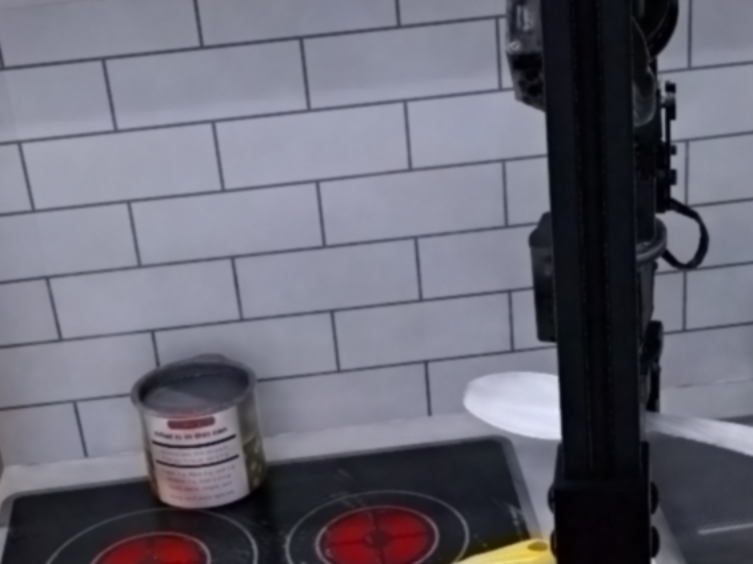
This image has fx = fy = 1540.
Would you say the toy food can is wider than 3.9 cm?
yes

depth of the toy food can
A rough figure will do.
Approximately 79 cm.

